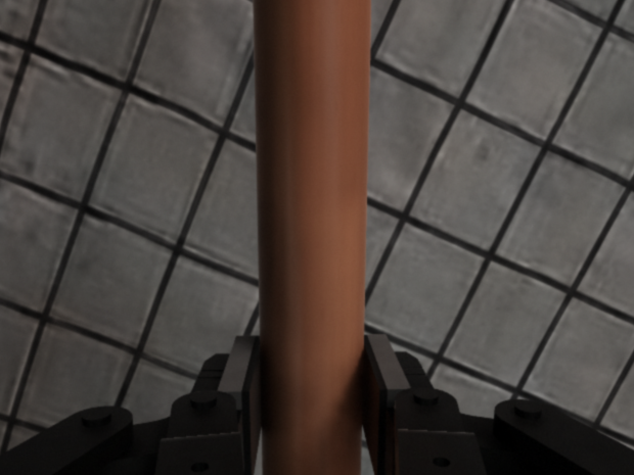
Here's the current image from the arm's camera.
Q1. Which is further off, the brown wooden stick at (322,92) or the point at (115,15)?
A1. The point at (115,15)

Q2. nearer the camera? the point at (269,35) or the point at (482,195)
A2. The point at (269,35)

Q3. From where this photo was taken, how far away is the point at (75,123)?
A3. 221mm

Q4. I need the actual distance from the brown wooden stick at (322,92) to the point at (75,123), not the on-screen one.
A4. 133mm

Q5. Estimate how far from the lens the point at (327,61) is.
A5. 123mm

Q6. Along the viewing direction, how far away is the point at (123,401)?
A6. 243mm

